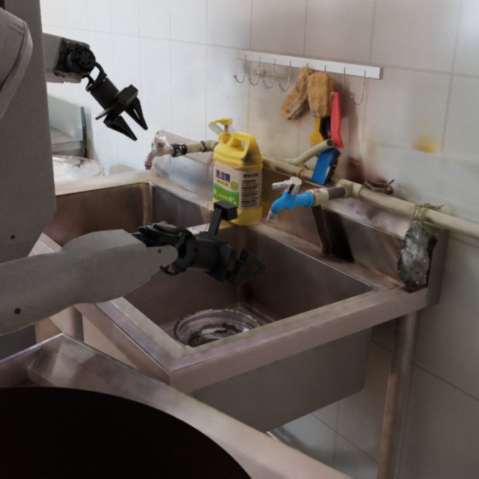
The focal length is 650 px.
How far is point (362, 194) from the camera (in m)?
1.344
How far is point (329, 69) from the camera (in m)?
1.418
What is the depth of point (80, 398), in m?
0.727
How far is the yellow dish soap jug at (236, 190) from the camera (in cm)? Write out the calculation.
Actual size ≈ 22.2 cm
Edge pixels: (236, 223), (238, 132)
Apparent size = √((238 - 236)² + (223 - 132)²) = 91 px
Distance = focal length × actual size / apparent size = 650 × 22.2 / 91 = 158.6 cm
